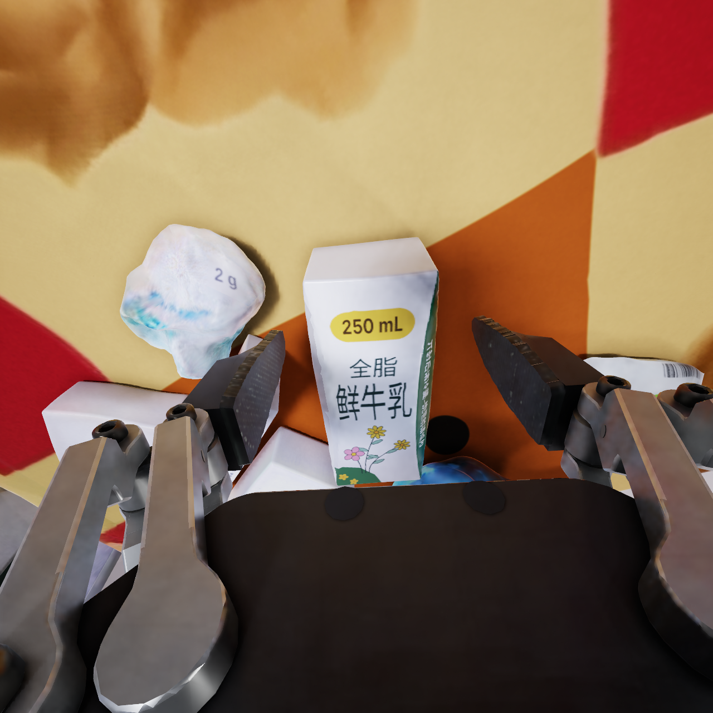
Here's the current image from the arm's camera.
**Question:** Estimate the camera's range to the white milk carton at column 364, row 359. In cm, please. No need to be exact. Digits only.
**Answer:** 13

**Question:** Work out how far point column 331, row 89 is from the camera's viewpoint. In cm, please. No need to be exact. Digits only.
**Answer:** 11

**Question:** Which is nearest the camera out of point column 154, row 60 and point column 591, row 332?
**Answer:** point column 154, row 60

